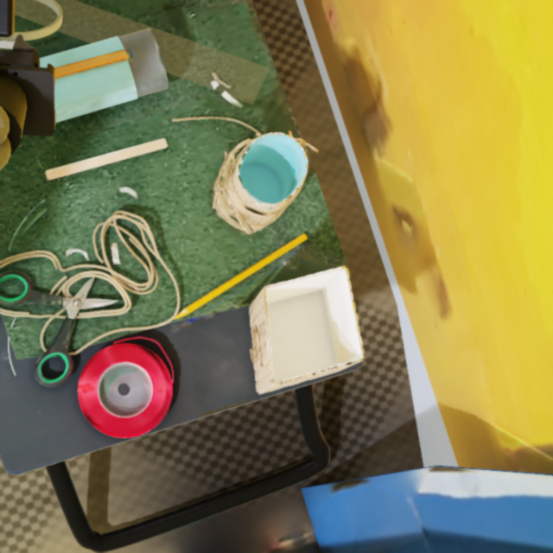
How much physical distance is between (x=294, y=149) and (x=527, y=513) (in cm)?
41.4

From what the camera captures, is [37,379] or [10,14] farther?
[37,379]

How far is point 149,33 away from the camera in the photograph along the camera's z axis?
45.70 inches

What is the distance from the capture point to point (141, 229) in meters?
1.172

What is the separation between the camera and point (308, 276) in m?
1.069

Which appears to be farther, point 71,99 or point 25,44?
point 71,99

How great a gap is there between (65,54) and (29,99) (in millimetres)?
197

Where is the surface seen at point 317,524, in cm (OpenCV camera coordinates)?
(4.9, 29.7, 136.8)

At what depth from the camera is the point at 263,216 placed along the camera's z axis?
111.8cm

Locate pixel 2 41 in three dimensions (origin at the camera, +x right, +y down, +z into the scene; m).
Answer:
(-0.249, -0.214, 1.037)

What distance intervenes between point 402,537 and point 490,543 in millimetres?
134

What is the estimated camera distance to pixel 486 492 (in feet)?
3.721

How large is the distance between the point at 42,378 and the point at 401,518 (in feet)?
1.365

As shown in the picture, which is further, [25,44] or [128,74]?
[128,74]

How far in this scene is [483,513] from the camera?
114.1cm

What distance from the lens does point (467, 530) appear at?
3.815 ft

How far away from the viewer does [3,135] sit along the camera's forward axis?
0.912 m
